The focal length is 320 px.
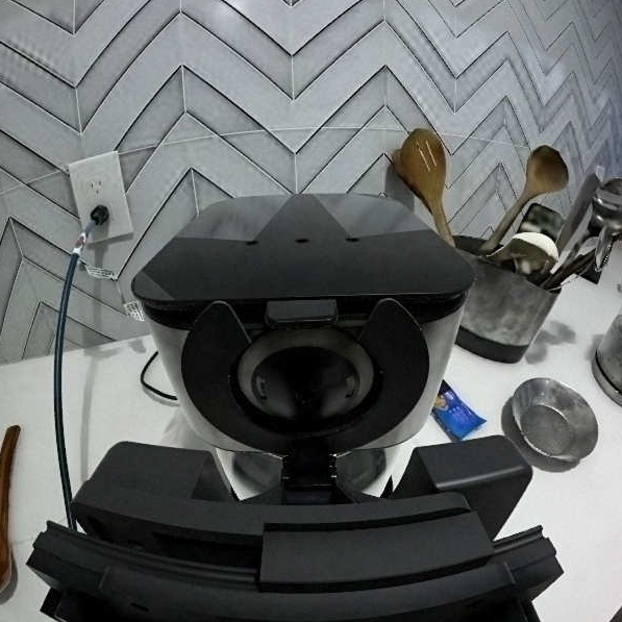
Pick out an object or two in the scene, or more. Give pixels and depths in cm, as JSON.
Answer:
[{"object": "flat grey utensil", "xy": [581, 208], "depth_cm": 33.1}, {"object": "white kitchen utensil", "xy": [533, 242], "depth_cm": 33.0}, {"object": "glass coffee pot", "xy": [206, 362], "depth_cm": 10.7}, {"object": "black coffee maker", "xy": [302, 238], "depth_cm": 14.0}, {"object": "large steel spoon", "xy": [607, 197], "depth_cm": 27.0}, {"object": "dark wooden ladle", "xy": [10, 440], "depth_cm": 28.0}]

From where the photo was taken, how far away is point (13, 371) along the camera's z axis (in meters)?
0.404

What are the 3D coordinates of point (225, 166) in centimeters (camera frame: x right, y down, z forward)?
(-11.9, -20.1, 40.5)

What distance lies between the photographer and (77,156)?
12.56 inches

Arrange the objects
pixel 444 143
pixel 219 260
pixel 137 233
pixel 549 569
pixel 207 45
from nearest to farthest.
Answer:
pixel 549 569
pixel 219 260
pixel 207 45
pixel 137 233
pixel 444 143

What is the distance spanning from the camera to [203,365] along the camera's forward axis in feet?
0.354

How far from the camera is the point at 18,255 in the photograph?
34.5 centimetres

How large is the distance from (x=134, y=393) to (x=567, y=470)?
56.6 centimetres

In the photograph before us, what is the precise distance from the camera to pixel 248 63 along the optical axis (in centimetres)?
33.3

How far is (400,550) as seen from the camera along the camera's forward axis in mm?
31

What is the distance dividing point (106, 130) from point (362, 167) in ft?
1.257

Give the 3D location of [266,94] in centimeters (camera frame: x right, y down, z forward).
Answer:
(-6.1, -29.5, 36.6)

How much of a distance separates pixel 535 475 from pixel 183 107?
0.621 meters

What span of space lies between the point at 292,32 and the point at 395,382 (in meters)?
0.462

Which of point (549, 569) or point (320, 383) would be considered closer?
point (549, 569)

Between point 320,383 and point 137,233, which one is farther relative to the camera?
point 137,233

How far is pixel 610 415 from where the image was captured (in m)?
0.306

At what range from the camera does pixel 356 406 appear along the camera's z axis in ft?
0.407
